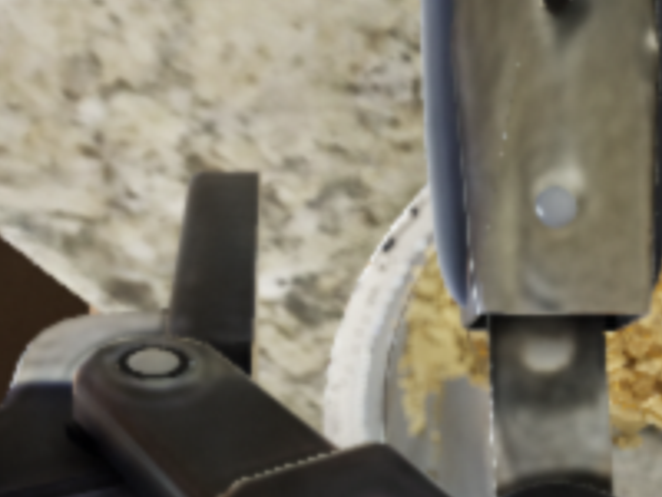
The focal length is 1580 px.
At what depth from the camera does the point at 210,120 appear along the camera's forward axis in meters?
0.393

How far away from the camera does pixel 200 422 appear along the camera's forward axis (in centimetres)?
11.0

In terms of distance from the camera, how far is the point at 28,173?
1.319 feet

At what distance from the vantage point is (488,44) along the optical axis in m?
0.172

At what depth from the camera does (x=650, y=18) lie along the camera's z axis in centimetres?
17.2

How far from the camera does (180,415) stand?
11.1cm

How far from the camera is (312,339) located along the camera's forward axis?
446 millimetres

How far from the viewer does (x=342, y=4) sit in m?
0.371

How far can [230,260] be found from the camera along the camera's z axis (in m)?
0.138
